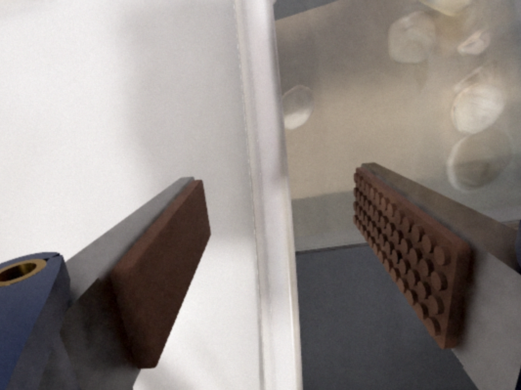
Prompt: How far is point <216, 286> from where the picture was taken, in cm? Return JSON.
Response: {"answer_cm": 18.8}

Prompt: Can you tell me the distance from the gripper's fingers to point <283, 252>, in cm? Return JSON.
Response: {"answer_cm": 3.6}

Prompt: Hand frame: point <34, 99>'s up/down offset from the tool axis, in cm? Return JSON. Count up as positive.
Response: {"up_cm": 3.2}

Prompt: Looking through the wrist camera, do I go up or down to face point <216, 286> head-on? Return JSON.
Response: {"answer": "down"}

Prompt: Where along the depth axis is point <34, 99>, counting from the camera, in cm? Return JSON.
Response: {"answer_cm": 21.6}

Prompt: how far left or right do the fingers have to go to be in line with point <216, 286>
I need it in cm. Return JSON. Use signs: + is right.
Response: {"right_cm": -3.7}

